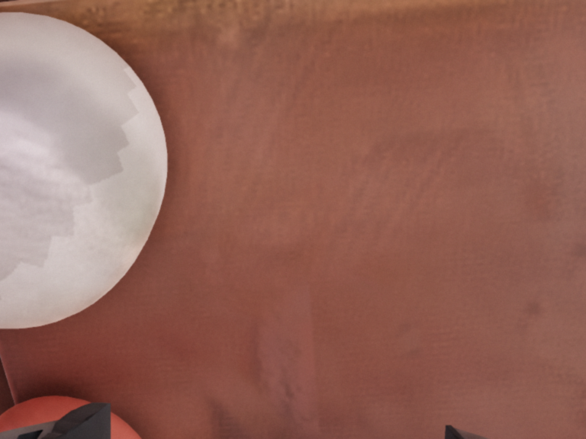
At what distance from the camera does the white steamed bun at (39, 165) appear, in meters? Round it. ~0.13 meters
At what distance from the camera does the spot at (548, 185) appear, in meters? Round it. ~0.19 meters
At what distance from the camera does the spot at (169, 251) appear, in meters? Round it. ~0.20 meters
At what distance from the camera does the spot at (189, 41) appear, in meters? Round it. ~0.17 meters
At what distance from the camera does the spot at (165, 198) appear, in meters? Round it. ~0.19 meters
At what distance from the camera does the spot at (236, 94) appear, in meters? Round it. ~0.18 meters
